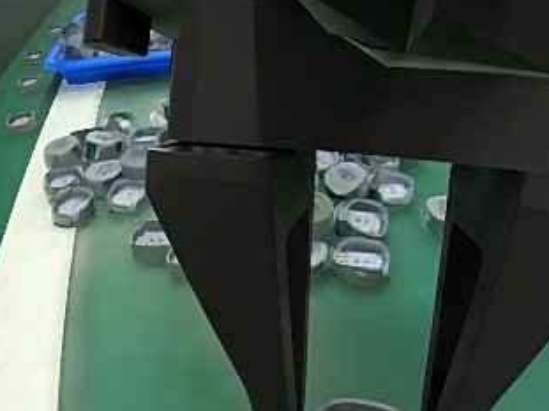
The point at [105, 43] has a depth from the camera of 8 cm.
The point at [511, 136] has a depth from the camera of 7 cm.
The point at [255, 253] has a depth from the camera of 8 cm.
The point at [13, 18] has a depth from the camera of 92 cm.
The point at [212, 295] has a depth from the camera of 9 cm.
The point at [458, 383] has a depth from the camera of 9 cm.
